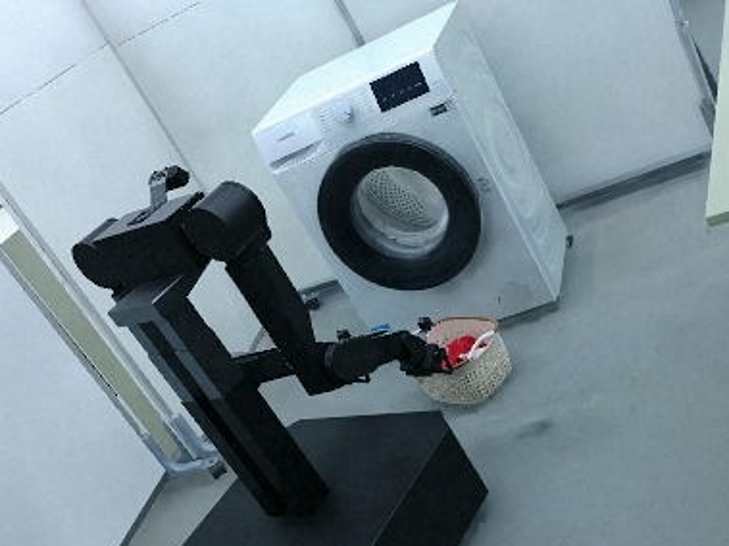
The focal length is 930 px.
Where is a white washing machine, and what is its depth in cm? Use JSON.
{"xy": [379, 143], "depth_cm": 255.1}
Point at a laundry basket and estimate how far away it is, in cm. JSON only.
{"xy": [487, 329], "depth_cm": 266.4}
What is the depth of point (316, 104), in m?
2.591
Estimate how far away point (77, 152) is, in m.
2.911
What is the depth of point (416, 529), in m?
1.979
